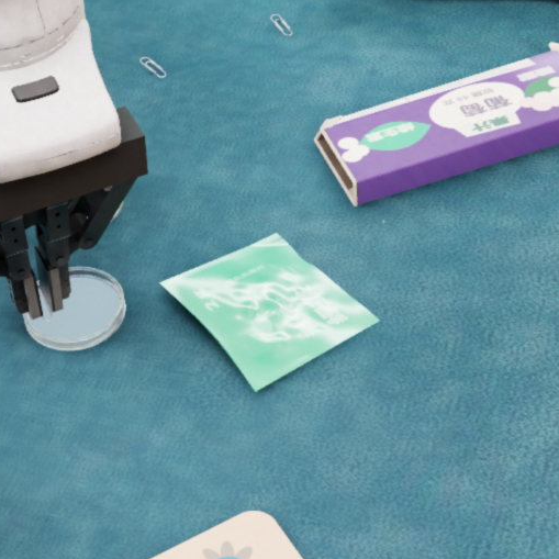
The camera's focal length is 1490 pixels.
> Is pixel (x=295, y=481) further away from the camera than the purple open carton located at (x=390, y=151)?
No
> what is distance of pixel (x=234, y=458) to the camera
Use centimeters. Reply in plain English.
I'd estimate 81.0 cm.
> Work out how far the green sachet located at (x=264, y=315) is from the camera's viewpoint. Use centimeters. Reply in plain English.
It's roughly 87.3 cm from the lens.
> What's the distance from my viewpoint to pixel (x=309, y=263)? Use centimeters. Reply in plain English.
Pixel (x=309, y=263) sits about 90.8 cm away.
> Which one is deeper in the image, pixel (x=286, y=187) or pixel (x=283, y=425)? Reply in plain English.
It's pixel (x=286, y=187).
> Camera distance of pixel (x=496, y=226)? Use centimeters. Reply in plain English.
92.3 cm from the camera.
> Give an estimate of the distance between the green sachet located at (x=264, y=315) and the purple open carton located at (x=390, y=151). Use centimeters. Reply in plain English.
14.7 cm
